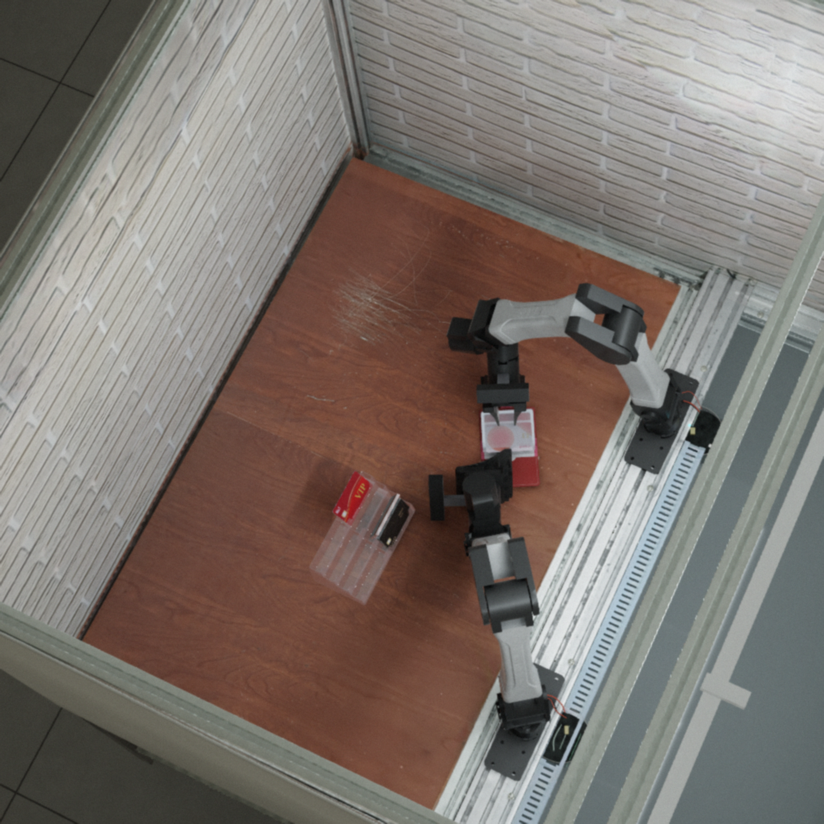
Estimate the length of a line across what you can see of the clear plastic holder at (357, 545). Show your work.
Actual size ≈ 20.4 cm
Edges: (334, 590), (388, 489)
Size in pixels = √((388 − 334)² + (590 − 489)²) = 115 px
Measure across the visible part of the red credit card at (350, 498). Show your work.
Actual size ≈ 8.5 cm
Edges: (340, 518), (363, 477)
Size in pixels = √((363 − 340)² + (518 − 477)²) = 47 px
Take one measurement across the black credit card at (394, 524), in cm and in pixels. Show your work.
Actual size ≈ 8.5 cm
Edges: (384, 544), (406, 503)
Size in pixels = √((406 − 384)² + (544 − 503)²) = 47 px
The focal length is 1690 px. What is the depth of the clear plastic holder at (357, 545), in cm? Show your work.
Depth = focal length × actual size / size in pixels = 1690 × 20.4 / 115 = 299.8 cm
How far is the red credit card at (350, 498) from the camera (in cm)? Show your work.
Depth = focal length × actual size / size in pixels = 1690 × 8.5 / 47 = 305.6 cm
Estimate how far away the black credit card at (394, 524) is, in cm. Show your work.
Depth = focal length × actual size / size in pixels = 1690 × 8.5 / 47 = 305.6 cm
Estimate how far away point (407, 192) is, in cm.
328.9
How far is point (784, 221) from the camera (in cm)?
290.2
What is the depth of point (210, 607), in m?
3.034
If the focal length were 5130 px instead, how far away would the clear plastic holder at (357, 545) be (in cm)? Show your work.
Depth = focal length × actual size / size in pixels = 5130 × 20.4 / 115 = 910.0 cm
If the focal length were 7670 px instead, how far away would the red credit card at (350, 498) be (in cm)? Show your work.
Depth = focal length × actual size / size in pixels = 7670 × 8.5 / 47 = 1387.1 cm
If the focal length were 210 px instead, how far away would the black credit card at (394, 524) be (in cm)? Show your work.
Depth = focal length × actual size / size in pixels = 210 × 8.5 / 47 = 38.0 cm
